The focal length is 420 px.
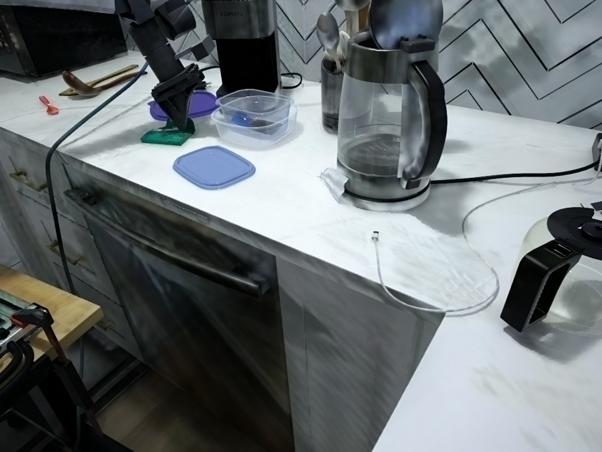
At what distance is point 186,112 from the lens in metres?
0.87

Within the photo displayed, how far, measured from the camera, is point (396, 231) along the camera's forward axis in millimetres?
608

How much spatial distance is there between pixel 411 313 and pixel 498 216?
22.7cm

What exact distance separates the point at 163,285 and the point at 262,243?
0.45 m

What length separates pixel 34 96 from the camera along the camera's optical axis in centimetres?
118.3

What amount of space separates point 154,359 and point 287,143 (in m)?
0.84

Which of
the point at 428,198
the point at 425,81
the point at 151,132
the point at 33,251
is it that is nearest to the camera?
the point at 425,81

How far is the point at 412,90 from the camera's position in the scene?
0.55 m

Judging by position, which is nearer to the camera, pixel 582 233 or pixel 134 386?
pixel 582 233

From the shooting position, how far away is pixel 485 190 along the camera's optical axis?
2.250 feet

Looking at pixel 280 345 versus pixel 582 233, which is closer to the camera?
pixel 582 233

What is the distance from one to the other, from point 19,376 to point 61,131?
563 millimetres

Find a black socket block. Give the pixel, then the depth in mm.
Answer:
(597, 147), 734 mm

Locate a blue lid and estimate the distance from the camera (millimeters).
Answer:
(208, 166), 790 millimeters

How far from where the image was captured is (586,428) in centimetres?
36.7

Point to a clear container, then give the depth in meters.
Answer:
[237, 132], 0.832 meters

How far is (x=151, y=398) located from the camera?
1.42m

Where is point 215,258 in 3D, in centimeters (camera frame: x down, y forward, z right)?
(6.0, 76.7, -15.6)

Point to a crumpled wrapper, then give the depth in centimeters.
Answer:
(333, 175), 68.7 centimeters

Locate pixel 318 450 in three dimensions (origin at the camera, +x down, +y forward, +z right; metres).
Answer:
(0.494, 0.924, 0.039)

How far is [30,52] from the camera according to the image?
49.08 inches

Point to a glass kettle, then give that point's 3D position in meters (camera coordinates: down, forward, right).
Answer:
(384,167), at (-0.085, 0.607, 0.120)
